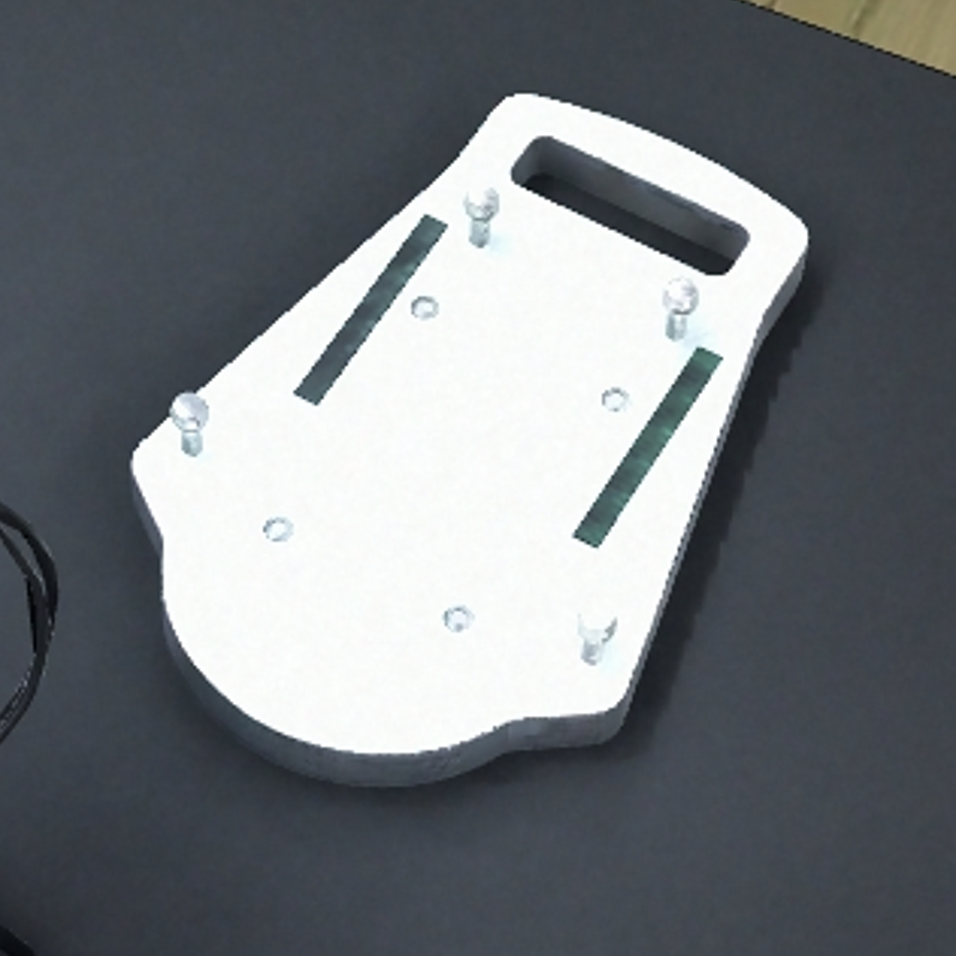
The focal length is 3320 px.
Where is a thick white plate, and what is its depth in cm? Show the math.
Pixel: (337, 479)
Edges: (236, 357), (689, 538)
Size in the image = sqrt((689 - 236)^2 + (538 - 357)^2) = 488 px
Physical size: about 17.0 cm
Distance = focal length * physical size / size in the image = 3320 * 17.0 / 488 = 115.7 cm
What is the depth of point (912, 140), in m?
1.233
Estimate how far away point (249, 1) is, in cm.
126.8
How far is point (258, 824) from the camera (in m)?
1.091
